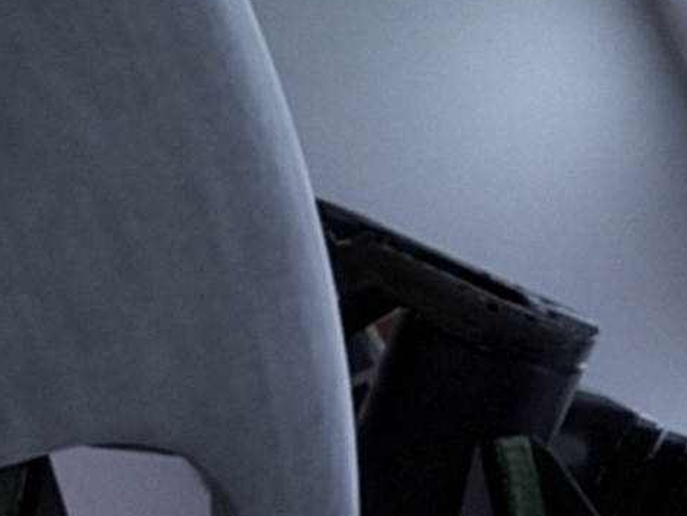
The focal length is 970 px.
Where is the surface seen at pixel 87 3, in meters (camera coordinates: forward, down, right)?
(0.067, -0.018, -0.018)

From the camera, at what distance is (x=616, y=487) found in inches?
15.56

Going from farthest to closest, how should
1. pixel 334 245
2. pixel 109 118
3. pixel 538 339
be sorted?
1. pixel 334 245
2. pixel 538 339
3. pixel 109 118

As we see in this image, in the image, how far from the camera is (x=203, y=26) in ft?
0.232

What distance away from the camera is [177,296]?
74 millimetres

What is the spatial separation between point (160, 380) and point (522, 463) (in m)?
0.040

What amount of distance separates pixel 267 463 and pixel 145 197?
0.024 meters

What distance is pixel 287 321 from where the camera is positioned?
3.03 inches

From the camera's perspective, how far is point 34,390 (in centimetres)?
7.3

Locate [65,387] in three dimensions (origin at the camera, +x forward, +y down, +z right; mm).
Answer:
(73, 10, -21)

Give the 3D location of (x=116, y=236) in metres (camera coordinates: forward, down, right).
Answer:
(0.071, -0.002, -0.017)

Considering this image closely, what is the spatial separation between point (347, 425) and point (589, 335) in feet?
1.003

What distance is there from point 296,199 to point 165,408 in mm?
20

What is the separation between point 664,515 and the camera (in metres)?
0.383

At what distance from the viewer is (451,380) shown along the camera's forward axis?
0.370m

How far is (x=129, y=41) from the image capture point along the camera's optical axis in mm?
68

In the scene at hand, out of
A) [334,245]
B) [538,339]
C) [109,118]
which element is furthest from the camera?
[334,245]

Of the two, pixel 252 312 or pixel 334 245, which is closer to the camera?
pixel 252 312

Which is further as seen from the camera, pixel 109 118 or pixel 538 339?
pixel 538 339

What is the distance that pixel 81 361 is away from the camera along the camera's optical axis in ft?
0.240

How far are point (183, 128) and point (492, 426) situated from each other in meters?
0.317

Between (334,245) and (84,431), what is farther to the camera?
(334,245)

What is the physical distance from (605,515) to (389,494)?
0.281 feet
